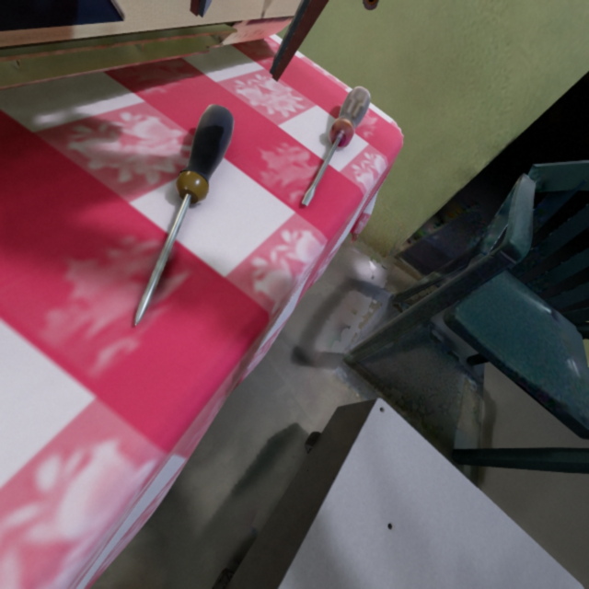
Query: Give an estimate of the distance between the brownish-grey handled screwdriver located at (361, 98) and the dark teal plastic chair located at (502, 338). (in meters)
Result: It's about 0.712 m.
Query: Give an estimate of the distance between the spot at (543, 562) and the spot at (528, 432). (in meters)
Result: It's about 0.858 m.
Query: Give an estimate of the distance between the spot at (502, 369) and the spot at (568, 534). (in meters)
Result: It's about 0.959 m.
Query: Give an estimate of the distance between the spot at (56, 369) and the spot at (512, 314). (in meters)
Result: It's about 1.009 m.
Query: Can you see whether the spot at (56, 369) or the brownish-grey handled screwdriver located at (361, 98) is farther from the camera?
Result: The brownish-grey handled screwdriver located at (361, 98) lies farther out.
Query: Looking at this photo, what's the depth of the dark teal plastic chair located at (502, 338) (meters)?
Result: 0.702 m or so.
